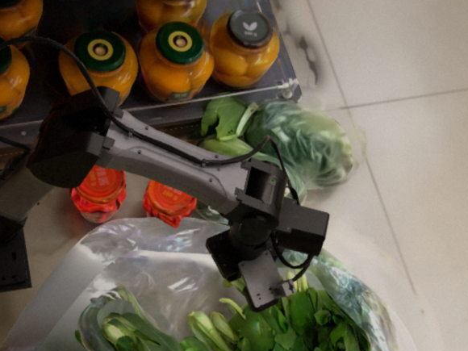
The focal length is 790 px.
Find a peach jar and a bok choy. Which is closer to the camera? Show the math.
Peach jar: pixel (172, 60), depth ≈ 136.1 cm
Bok choy: pixel (277, 316), depth ≈ 117.9 cm
Compare the depths: 117.9 < 136.1
Answer: bok choy
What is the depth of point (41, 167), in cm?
94.7
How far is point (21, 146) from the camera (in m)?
0.977
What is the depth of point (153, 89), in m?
1.431
